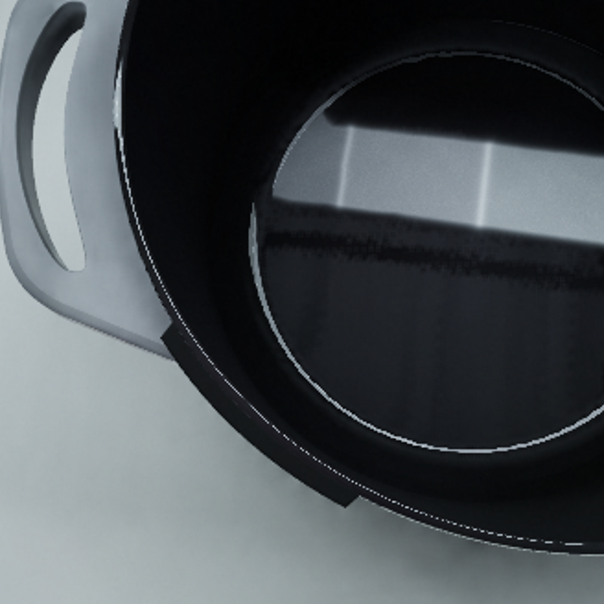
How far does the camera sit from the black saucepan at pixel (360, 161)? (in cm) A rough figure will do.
20 cm

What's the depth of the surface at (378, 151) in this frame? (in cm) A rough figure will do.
20 cm

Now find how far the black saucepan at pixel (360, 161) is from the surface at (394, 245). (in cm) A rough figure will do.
2 cm

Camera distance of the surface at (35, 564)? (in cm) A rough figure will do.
19 cm

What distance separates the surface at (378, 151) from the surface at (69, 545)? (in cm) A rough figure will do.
11 cm

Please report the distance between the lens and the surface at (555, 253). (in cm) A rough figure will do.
19 cm

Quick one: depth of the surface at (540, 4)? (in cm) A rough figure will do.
20 cm

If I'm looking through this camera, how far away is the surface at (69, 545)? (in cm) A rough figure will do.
19 cm

